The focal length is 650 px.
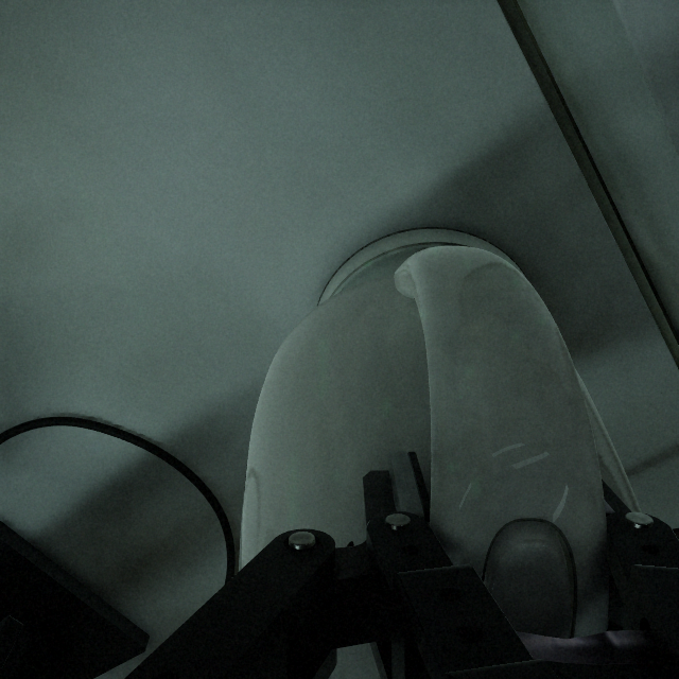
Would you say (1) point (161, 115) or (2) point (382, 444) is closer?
(2) point (382, 444)

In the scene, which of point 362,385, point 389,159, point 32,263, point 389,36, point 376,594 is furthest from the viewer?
point 32,263

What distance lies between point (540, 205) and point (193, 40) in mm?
240

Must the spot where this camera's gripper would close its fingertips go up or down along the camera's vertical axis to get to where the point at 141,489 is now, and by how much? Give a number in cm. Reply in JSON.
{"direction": "down", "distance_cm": 8.6}

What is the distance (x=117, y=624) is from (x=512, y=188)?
509 millimetres

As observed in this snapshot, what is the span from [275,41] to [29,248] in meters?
0.218

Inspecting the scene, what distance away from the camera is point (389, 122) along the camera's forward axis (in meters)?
0.407

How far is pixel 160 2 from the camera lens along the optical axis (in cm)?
37.9

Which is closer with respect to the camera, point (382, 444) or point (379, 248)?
point (382, 444)

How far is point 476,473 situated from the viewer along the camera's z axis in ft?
0.396

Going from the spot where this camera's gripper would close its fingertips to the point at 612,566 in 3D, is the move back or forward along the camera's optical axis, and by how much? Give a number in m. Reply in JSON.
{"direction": "back", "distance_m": 0.053}

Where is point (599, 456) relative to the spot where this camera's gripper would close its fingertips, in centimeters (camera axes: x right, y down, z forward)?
(4.9, -0.1, 4.0)

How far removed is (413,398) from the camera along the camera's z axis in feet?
0.690

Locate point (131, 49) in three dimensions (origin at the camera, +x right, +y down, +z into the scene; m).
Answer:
(-0.125, -0.174, 0.391)

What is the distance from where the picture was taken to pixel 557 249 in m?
0.442

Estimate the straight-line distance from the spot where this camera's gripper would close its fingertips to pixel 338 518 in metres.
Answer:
0.038

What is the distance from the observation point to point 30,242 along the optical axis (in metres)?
0.447

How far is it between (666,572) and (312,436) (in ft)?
0.432

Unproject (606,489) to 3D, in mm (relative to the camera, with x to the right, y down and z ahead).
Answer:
(62, 35, 150)

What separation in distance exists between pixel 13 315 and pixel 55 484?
154 mm

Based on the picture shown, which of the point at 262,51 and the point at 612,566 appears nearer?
the point at 612,566

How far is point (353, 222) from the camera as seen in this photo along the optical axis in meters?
0.436

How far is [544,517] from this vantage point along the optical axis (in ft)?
0.387

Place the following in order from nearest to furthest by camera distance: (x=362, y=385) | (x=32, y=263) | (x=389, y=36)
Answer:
(x=362, y=385) < (x=389, y=36) < (x=32, y=263)

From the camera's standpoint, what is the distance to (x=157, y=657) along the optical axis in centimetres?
9.1

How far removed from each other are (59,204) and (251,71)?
6.15 inches

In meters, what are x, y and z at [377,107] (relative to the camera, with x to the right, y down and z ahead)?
(0.023, -0.143, 0.403)
